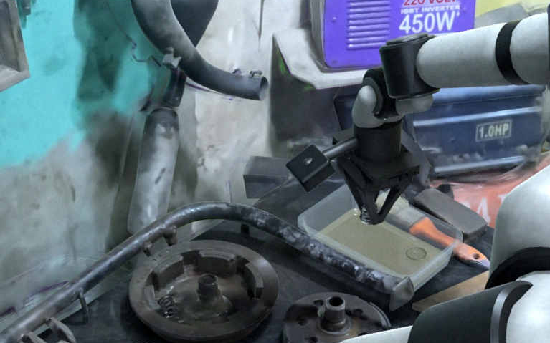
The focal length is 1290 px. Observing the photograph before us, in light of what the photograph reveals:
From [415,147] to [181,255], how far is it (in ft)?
2.626

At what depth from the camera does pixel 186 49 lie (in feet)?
6.385

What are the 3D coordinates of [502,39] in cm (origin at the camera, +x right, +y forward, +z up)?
(21.7, 122.7, 12.7)

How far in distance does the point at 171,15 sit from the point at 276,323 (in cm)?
61.6

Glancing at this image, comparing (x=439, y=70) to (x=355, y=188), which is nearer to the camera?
(x=439, y=70)

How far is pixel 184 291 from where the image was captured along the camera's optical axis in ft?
4.847

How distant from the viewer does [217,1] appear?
2087 mm

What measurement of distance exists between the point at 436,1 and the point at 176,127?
1.687 ft

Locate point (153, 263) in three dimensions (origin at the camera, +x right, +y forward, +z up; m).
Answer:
(-0.138, 1.475, -0.106)

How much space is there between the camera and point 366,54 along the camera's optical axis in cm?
228.4

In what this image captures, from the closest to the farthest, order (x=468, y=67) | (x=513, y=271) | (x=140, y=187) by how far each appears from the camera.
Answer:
(x=513, y=271) < (x=468, y=67) < (x=140, y=187)

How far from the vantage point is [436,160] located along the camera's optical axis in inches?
94.38

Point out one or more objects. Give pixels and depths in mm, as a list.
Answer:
- exhaust pipe (167, 9): 1873 mm

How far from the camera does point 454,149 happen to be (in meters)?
2.390

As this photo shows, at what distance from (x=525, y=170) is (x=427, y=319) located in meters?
1.799

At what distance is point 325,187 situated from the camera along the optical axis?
1650 mm

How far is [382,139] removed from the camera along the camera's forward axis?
1.463m

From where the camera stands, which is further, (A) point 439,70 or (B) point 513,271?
(A) point 439,70
